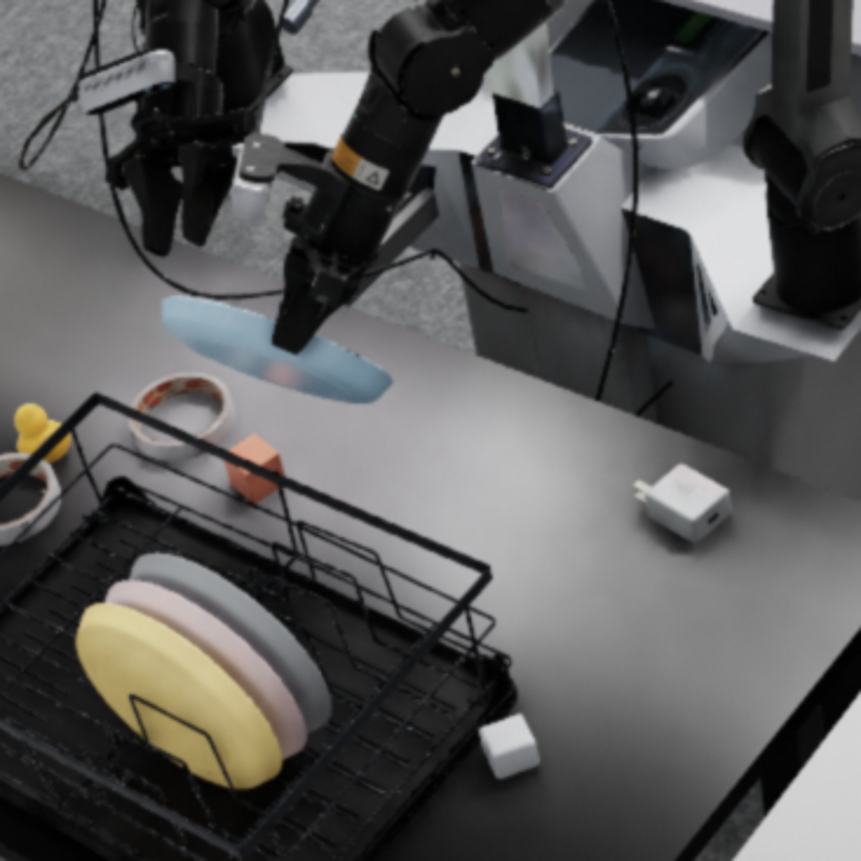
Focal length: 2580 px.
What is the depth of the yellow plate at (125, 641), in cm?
186.2
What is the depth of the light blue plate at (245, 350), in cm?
190.5
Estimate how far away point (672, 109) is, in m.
2.214
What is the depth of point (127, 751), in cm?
197.8
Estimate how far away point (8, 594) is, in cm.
213.8
